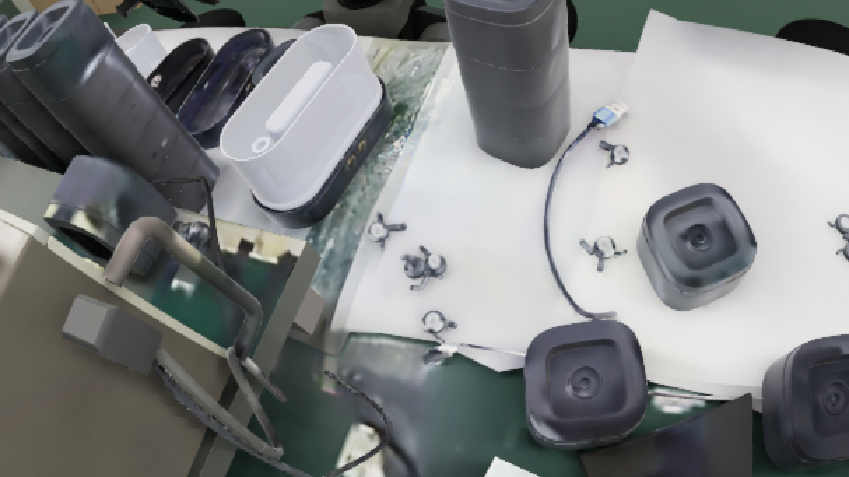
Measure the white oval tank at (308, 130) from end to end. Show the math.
True size ≈ 16.3 cm
Edges: (253, 197), (367, 60)
Apparent size = √((367 - 253)² + (197 - 60)²) = 178 px
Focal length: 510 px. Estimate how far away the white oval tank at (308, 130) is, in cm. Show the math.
Depth = focal length · true size / apparent size = 510 · 16.3 / 178 = 46.7 cm
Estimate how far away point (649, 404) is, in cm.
30.9
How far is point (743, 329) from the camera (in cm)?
30.2
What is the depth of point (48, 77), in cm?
35.0
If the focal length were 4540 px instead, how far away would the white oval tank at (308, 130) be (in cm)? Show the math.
Depth = focal length · true size / apparent size = 4540 · 16.3 / 178 = 415.7 cm
